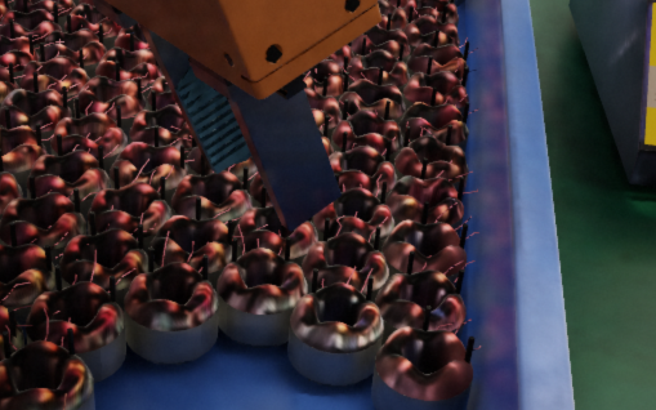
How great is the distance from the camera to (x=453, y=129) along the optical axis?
52.2 centimetres

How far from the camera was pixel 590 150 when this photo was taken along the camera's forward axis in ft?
1.888

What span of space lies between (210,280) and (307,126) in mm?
97

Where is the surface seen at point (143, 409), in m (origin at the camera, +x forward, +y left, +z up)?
(0.378, 0.066, -0.074)

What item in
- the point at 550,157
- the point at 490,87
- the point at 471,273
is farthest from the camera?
the point at 550,157

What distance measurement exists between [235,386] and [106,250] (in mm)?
80

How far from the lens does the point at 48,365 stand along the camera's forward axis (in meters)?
0.362

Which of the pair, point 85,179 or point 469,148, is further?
point 469,148

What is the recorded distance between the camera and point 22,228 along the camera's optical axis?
1.380 ft

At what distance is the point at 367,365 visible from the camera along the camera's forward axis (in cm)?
39.2

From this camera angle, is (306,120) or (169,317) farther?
(169,317)

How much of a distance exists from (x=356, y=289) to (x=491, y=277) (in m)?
0.052

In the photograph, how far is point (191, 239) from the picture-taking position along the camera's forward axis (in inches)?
17.24

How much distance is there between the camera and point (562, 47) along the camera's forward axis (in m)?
0.691

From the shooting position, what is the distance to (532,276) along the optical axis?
1.137 feet

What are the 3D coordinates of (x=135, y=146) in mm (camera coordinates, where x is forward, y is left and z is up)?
(480, 88, 27)

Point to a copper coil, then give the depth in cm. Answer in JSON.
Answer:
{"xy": [173, 329], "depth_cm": 38.6}

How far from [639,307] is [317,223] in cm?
14.6
